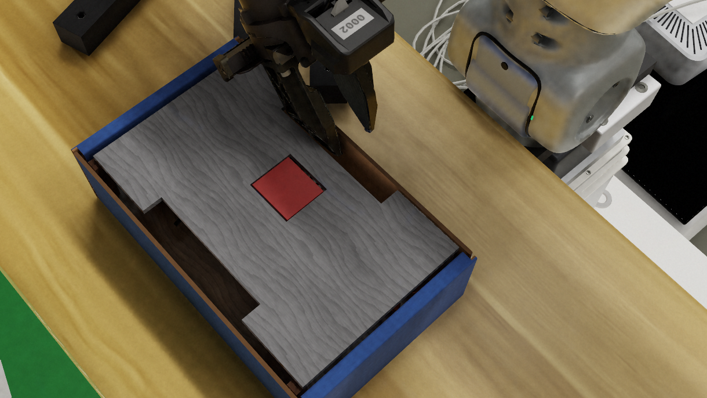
Say the depth of point [641, 109].
67.9cm.
How distant is the cover near [206, 152] from the block near [89, 21]?
16.7cm.
Find the difference in distance from the camera, point [641, 166] versus the cover near [206, 152].
69.3cm.
camera to the block near [89, 21] distance pls
59.3cm.
What depth would a depth sensor at the camera report for point [495, 82]?
56.9cm.
Point [141, 240] closer than 80cm to the lens?
Yes.
how much farther is point [72, 123] compared to point [387, 271]
11.2cm.
